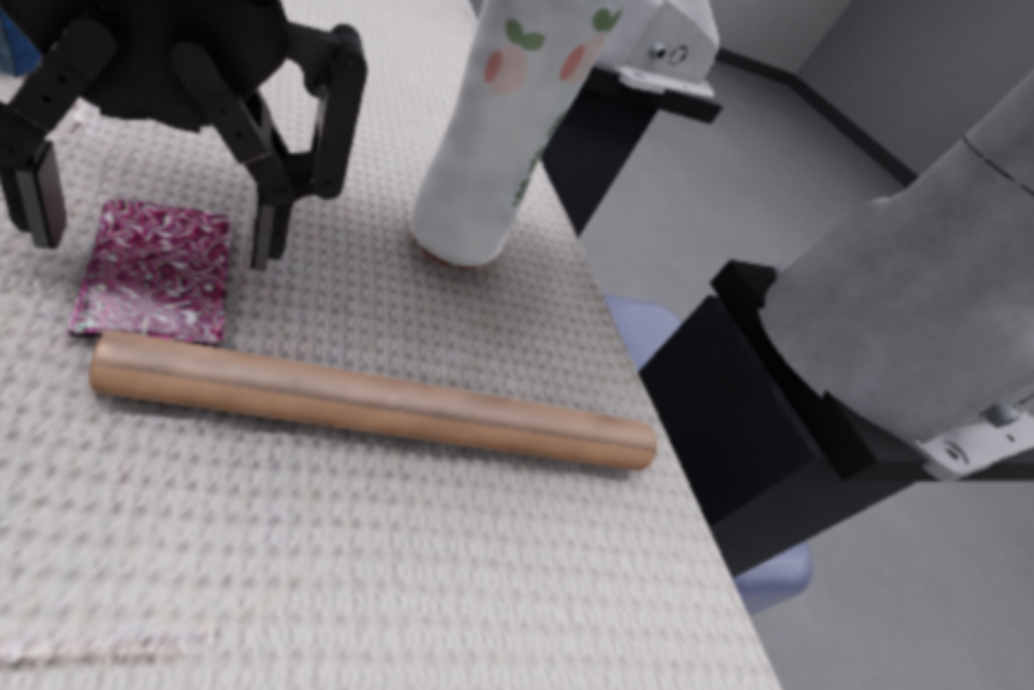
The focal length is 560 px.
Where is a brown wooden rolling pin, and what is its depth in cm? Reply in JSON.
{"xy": [473, 418], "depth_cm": 23.9}
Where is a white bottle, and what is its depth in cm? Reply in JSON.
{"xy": [469, 214], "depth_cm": 30.6}
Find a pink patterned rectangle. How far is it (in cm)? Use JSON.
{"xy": [151, 249], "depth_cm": 26.6}
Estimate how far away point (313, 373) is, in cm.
22.5
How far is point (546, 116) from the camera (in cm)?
27.0
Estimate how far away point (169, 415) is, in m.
0.221
